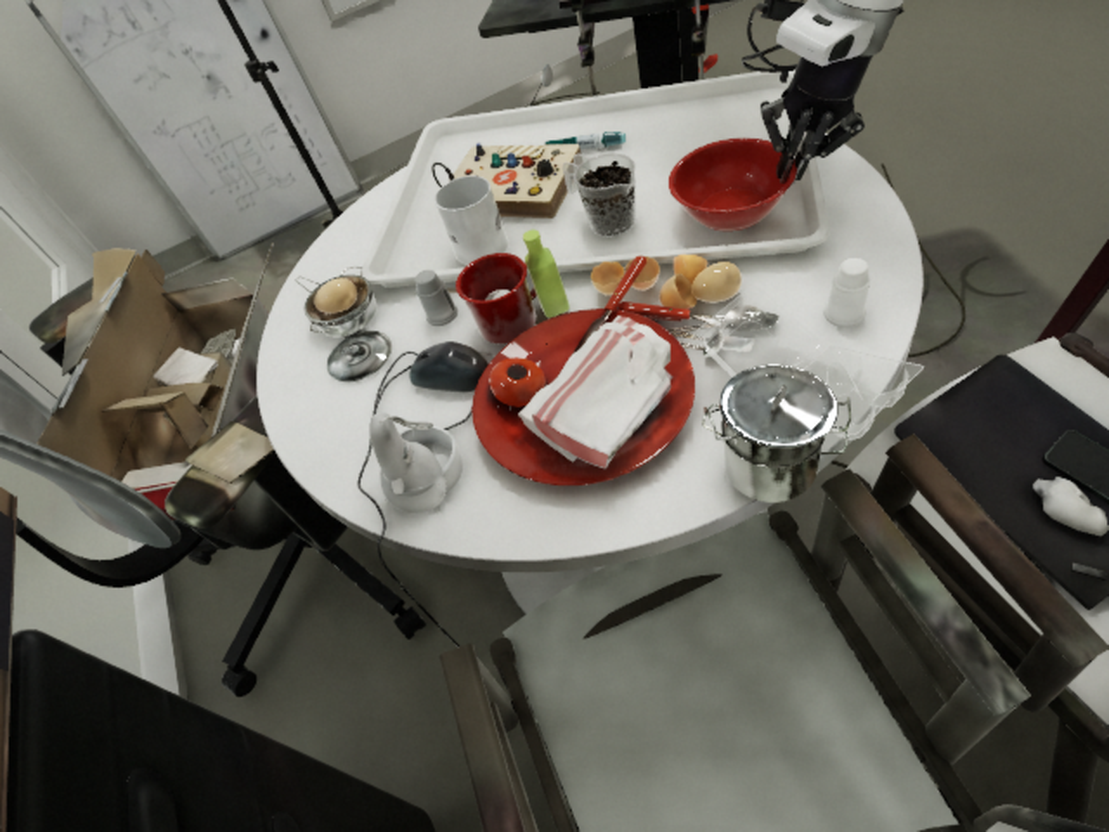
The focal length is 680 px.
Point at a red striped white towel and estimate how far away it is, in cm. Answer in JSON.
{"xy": [619, 378], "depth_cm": 71.1}
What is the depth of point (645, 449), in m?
0.714
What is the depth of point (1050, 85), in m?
2.166
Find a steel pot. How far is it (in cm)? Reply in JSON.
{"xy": [775, 477], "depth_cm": 63.0}
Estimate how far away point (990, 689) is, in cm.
67.1
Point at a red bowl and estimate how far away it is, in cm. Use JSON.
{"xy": [747, 169], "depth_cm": 95.2}
